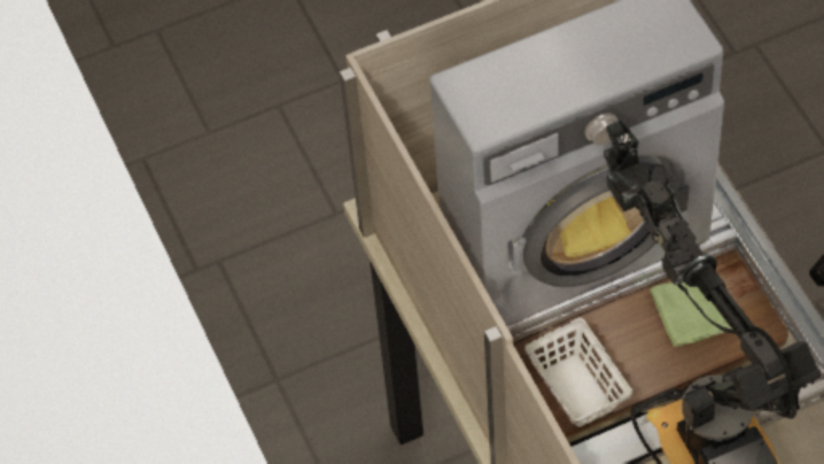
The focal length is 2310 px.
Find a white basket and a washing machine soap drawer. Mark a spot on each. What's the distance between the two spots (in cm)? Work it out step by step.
White basket: pixel (572, 387), depth ≈ 342.7 cm
Washing machine soap drawer: pixel (544, 147), depth ≈ 313.4 cm
Difference in the image plane ≈ 35.0 cm
Depth difference = 342.7 - 313.4 = 29.3 cm
Distance = √(difference in the image plane² + depth difference²) = √(35.0² + 29.3²) = 45.6 cm
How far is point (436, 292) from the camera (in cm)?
346.4
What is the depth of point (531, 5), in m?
3.515
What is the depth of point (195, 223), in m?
4.680
